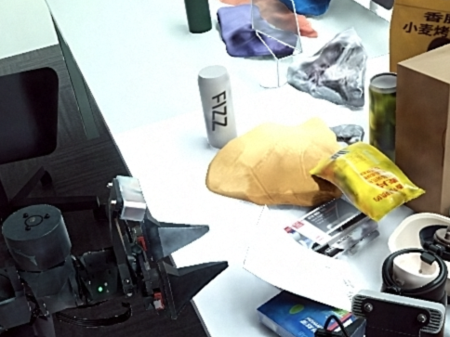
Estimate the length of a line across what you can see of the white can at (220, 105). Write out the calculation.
True size ~ 5.6 cm
Opposite edges: (202, 109), (233, 104)
Size in the image = sqrt((233 - 202)**2 + (109 - 104)**2) = 31 px
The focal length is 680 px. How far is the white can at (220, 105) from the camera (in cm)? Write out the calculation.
Depth = focal length * true size / size in the image = 680 * 5.6 / 31 = 122.8 cm
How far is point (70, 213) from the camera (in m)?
2.448
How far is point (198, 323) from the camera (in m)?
1.946
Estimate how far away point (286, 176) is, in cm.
108.6
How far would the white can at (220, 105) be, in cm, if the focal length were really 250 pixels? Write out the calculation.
Depth = focal length * true size / size in the image = 250 * 5.6 / 31 = 45.2 cm
